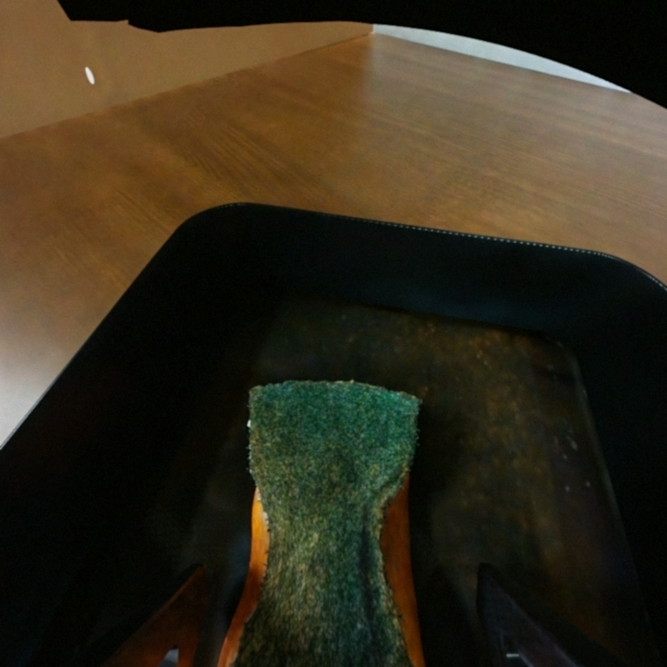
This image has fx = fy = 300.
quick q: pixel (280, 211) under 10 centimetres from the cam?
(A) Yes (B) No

(B) No

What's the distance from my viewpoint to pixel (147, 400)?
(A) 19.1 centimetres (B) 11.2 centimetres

(B) 11.2 centimetres

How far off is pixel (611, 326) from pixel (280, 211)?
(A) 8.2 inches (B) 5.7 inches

(B) 5.7 inches

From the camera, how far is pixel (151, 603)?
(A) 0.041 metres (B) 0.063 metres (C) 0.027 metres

(B) 0.063 metres

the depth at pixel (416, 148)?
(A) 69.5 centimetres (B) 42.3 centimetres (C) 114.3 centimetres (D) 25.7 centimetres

(D) 25.7 centimetres

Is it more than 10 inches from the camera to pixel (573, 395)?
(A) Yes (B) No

(B) No

